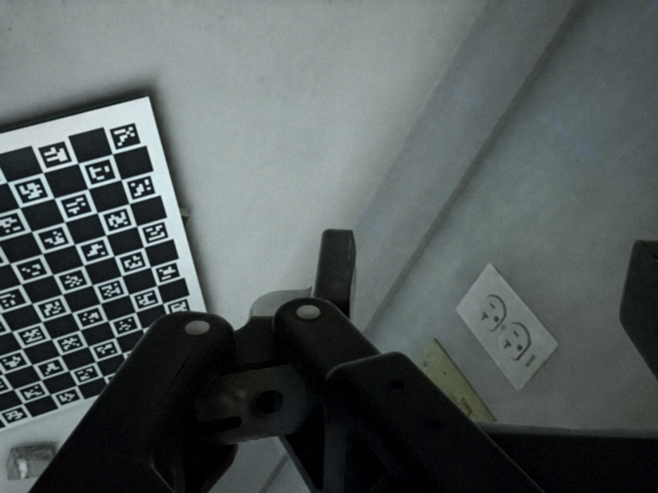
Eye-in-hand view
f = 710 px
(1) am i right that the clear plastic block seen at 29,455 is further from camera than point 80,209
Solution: Yes.
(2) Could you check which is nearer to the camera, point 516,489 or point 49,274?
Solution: Point 516,489.
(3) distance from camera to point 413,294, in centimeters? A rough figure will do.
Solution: Approx. 80 cm.
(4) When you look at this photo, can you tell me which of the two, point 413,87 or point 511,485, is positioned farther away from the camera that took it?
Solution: Point 413,87.
